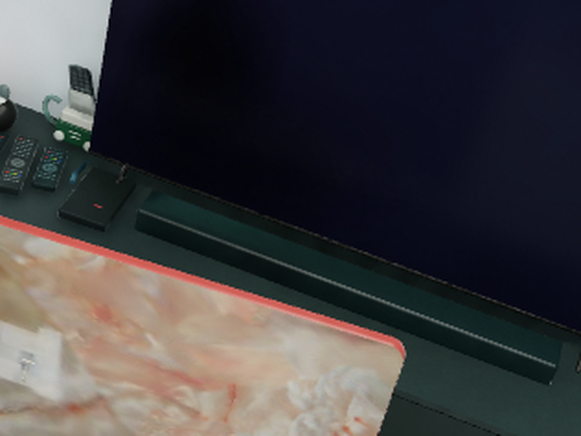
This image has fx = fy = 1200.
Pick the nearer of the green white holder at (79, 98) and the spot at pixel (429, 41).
the spot at pixel (429, 41)
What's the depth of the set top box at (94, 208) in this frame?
242 cm
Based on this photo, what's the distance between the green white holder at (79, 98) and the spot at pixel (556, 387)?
115 cm
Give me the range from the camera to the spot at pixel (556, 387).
234 cm
